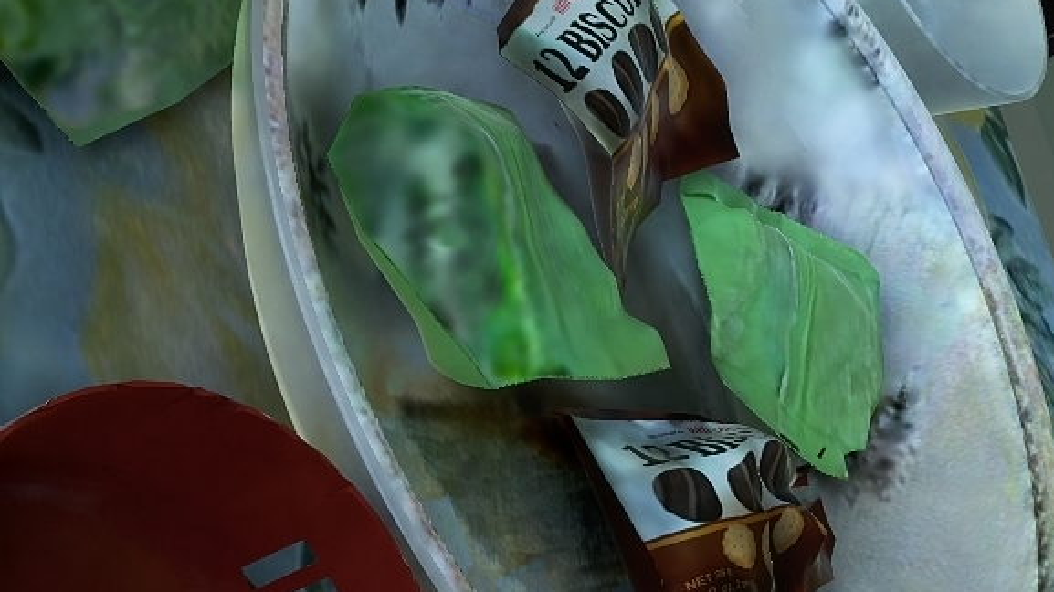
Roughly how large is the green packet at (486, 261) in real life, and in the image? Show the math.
Physical size ≈ 8.7 cm
Edge pixels: (374, 91), (564, 378)
Size in the image = √((564 - 374)² + (378 - 91)²) = 344 px
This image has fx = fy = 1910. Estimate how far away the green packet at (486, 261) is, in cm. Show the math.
Distance from the camera = focal length × physical size / size in the image = 1910 × 8.7 / 344 = 48.3 cm
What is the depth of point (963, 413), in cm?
62.8
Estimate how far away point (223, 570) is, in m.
0.396
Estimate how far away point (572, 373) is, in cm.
49.2
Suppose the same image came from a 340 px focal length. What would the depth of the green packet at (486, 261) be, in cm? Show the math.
Distance from the camera = focal length × physical size / size in the image = 340 × 8.7 / 344 = 8.6 cm
